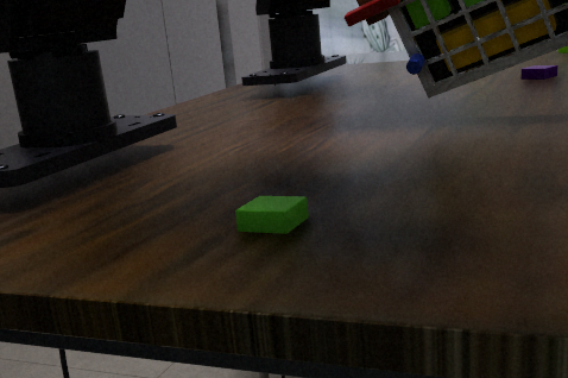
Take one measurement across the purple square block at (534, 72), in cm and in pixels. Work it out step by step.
Physical size ~ 3.6 cm
Endpoints: (521, 72), (557, 72)
Size in pixels = 557 - 521 = 36 px
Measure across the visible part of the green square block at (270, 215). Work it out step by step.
Physical size ~ 3.7 cm
Endpoints: (236, 215), (308, 215)
Size in pixels = 308 - 236 = 72 px
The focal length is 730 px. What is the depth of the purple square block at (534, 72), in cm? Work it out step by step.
Distance from the camera = focal length * physical size / size in pixels = 730 * 3.6 / 36 = 73.0 cm
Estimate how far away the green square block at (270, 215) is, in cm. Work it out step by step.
Distance from the camera = focal length * physical size / size in pixels = 730 * 3.7 / 72 = 37.5 cm
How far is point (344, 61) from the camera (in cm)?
97.1
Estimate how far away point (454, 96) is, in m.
0.709
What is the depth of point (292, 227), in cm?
35.2
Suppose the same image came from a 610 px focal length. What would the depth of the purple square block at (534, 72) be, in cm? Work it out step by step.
Distance from the camera = focal length * physical size / size in pixels = 610 * 3.6 / 36 = 61.0 cm
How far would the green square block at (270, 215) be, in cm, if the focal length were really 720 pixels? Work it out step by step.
Distance from the camera = focal length * physical size / size in pixels = 720 * 3.7 / 72 = 37.0 cm
